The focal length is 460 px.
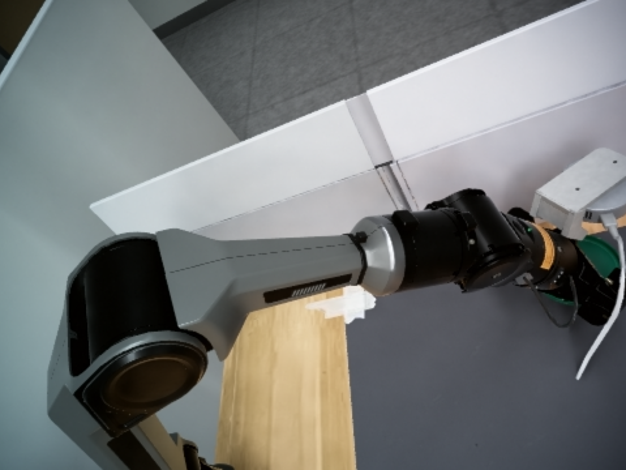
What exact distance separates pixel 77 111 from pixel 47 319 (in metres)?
0.50

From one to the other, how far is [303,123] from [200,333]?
27.3 cm

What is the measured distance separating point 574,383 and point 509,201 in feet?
0.67

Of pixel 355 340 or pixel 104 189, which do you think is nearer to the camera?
pixel 355 340

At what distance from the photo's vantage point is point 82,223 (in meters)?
1.01

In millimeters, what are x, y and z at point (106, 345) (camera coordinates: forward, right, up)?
(234, -107, -57)

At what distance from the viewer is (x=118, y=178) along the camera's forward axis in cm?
115.1

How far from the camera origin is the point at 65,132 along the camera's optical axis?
103.1cm

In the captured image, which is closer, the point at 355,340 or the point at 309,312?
the point at 355,340

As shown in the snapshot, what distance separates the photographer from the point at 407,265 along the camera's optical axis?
311mm

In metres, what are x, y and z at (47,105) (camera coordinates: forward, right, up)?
(1.002, -0.589, 0.288)

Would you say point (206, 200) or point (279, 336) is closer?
point (206, 200)

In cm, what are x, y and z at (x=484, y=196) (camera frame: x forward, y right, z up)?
(36.3, 13.1, 3.0)

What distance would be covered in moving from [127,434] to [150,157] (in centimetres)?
109.3

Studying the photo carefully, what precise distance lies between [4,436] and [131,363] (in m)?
0.71

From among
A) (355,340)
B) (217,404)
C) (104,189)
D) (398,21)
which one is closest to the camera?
(355,340)

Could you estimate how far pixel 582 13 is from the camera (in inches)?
15.18

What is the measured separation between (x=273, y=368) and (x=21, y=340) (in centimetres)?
49.8

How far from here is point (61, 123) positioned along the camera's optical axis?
1.03 m

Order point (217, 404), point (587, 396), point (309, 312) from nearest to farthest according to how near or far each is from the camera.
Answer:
1. point (587, 396)
2. point (309, 312)
3. point (217, 404)

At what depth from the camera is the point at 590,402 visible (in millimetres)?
472

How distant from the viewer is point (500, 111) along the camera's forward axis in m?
0.45

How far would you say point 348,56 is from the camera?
223.8 cm
